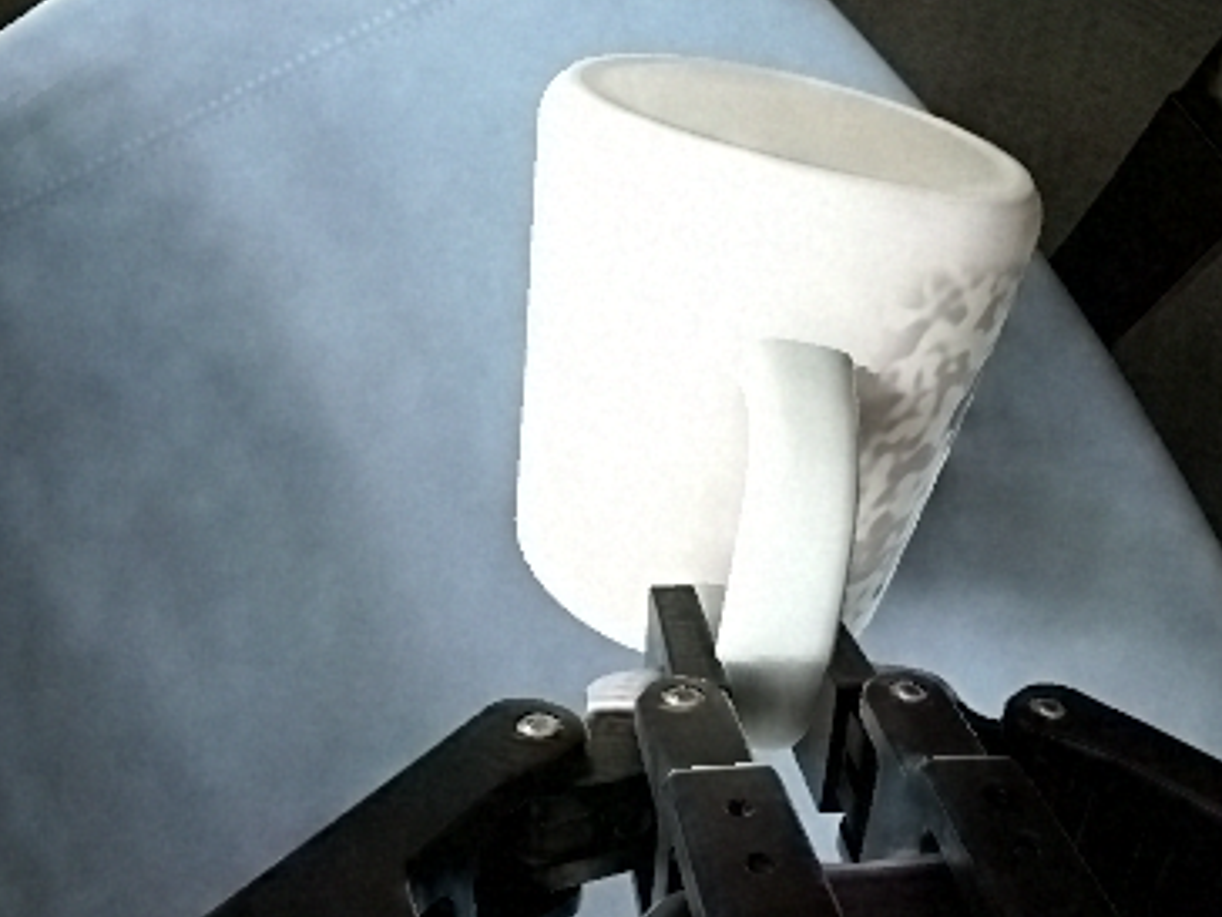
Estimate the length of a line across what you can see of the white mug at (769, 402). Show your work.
True size ≈ 8.4 cm
Edge pixels: (530, 302), (939, 473)
Size in pixels = √((939 − 530)² + (473 − 302)²) = 443 px
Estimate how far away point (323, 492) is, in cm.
26.7
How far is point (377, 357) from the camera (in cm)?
27.3
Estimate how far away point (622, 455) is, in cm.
18.0
